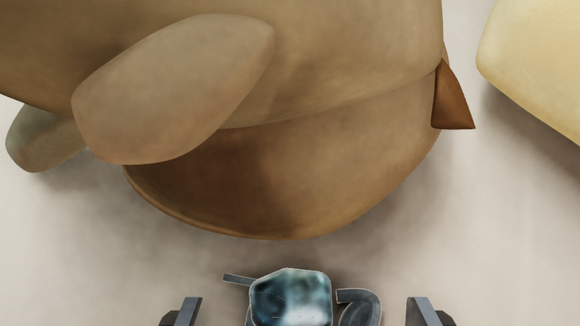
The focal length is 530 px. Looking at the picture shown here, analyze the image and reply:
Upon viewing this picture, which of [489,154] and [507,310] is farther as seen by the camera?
[489,154]

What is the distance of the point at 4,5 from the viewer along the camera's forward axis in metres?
0.120

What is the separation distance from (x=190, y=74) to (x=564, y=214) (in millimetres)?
199

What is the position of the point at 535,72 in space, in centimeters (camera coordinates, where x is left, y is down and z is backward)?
(-9.6, -3.5, -20.6)

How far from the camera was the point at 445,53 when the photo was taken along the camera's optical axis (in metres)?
0.211

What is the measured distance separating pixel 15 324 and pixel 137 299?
5.5 centimetres

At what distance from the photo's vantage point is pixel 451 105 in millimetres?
179

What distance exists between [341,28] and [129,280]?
15.8 centimetres

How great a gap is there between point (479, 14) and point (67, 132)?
0.210 metres

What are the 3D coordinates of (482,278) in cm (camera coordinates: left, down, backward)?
(-8.6, 5.2, -23.5)

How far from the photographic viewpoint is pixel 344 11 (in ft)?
0.461

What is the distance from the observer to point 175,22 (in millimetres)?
125

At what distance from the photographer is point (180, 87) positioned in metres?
0.118

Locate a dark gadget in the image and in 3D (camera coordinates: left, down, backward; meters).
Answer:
(298, 313), at (-0.003, 0.060, -0.211)

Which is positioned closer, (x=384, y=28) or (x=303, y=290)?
(x=384, y=28)

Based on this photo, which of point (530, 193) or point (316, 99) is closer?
point (316, 99)

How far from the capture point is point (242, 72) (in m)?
0.123

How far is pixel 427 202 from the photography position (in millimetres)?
246
